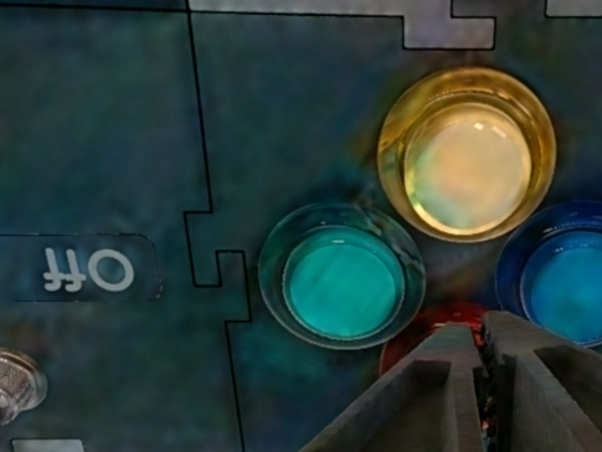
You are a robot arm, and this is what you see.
I'd like the distance from the camera to the point at (25,391).
a. 3.2 inches
b. 6.8 inches

b

Depth-wise, which is further back, the point at (1,348) or the point at (493,335)?
a. the point at (493,335)
b. the point at (1,348)

b

which one closer to camera, the point at (97,277) or the point at (283,65)?
a. the point at (283,65)
b. the point at (97,277)

a

Would you say the point at (125,66) lies more than 3 inches from where the camera is?
a. No
b. Yes

b

